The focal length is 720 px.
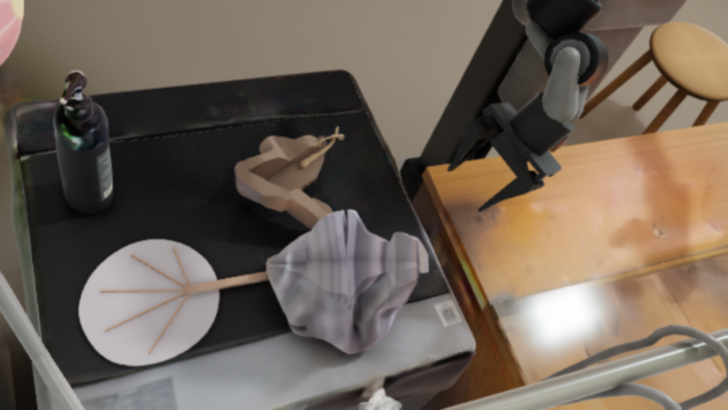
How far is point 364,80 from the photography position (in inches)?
95.17

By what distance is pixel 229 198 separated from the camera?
1.044m

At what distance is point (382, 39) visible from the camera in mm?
2542

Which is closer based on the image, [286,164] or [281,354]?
[281,354]

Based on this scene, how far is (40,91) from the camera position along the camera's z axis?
2083mm

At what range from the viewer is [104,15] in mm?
2290

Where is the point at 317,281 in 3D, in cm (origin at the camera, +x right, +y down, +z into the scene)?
(-5.7, 9.5, 89.5)

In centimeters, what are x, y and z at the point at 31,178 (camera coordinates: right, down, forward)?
(-45.4, -3.7, 99.0)

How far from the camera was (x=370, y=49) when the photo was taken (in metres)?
2.500

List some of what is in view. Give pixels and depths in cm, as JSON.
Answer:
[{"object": "grey cable", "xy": [643, 343], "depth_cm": 50.7}, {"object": "grey cloth cap", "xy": [345, 287], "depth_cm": 88.9}, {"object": "black pump bottle", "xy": [76, 109], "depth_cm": 83.5}, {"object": "grey wall rail", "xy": [677, 352], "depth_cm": 48.1}]

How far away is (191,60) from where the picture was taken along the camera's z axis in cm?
228.0

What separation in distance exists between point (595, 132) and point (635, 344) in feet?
7.111

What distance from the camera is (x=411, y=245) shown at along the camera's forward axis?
92.0cm

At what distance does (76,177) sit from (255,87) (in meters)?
0.363

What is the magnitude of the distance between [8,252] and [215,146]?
3.288 ft

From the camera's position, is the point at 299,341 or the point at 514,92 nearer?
the point at 299,341

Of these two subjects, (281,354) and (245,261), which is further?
(245,261)

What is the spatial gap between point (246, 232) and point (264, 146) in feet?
0.419
